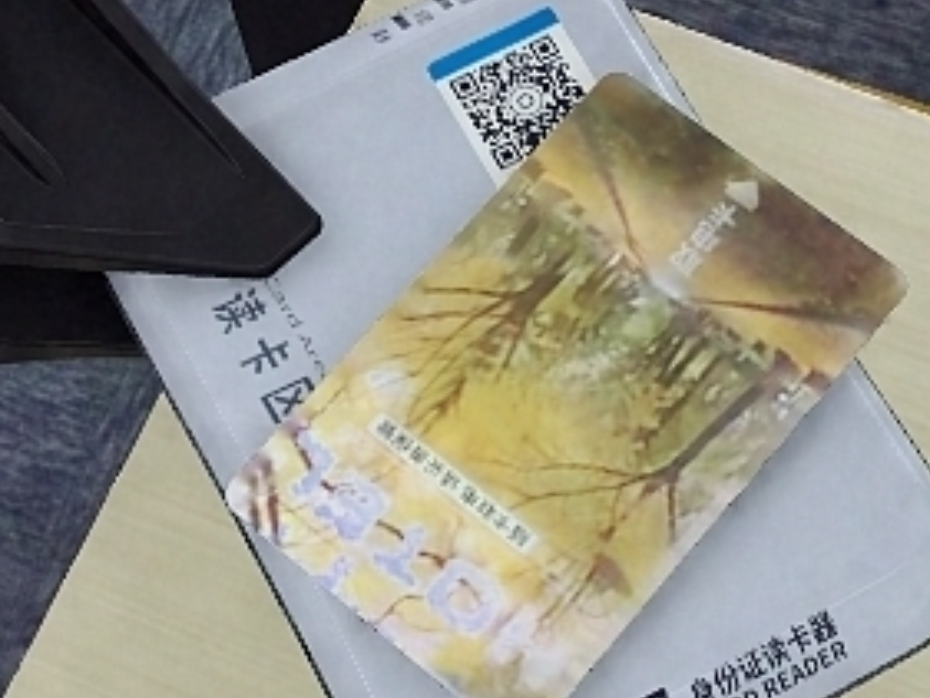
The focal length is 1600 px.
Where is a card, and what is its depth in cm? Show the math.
Pixel: (637, 382)
Endpoints: (368, 624), (756, 166)
Apparent size = √((756 - 368)² + (624 - 166)²) = 600 px
Physical size ≈ 8.5 cm
Depth = focal length × physical size / apparent size = 1600 × 8.5 / 600 = 22.7 cm
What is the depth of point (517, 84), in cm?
23.5
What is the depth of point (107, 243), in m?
0.223
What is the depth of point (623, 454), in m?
0.216
